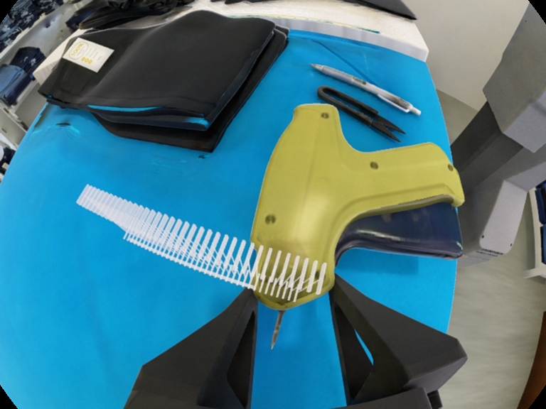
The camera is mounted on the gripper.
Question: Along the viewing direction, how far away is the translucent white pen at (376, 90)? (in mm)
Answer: 215 mm

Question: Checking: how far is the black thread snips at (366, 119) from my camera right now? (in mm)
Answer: 199 mm

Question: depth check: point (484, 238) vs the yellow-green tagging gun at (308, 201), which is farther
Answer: point (484, 238)

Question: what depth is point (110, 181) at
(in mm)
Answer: 200 mm

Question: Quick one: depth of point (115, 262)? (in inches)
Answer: 6.6 in

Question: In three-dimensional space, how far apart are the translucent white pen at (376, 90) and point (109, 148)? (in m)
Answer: 0.324 m

